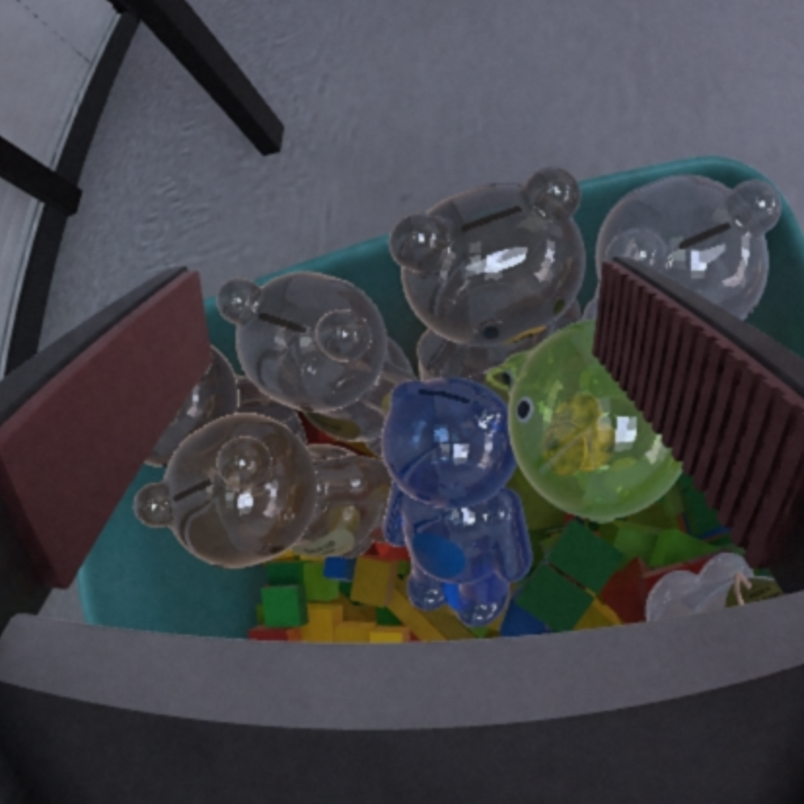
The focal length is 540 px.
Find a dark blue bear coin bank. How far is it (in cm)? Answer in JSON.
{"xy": [472, 448], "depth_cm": 23.2}
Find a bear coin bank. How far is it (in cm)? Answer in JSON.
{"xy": [257, 497], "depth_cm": 22.5}
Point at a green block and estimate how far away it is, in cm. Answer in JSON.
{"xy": [287, 602], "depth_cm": 37.8}
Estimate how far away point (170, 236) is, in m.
0.609
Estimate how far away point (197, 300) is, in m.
0.106
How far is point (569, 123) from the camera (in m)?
0.488
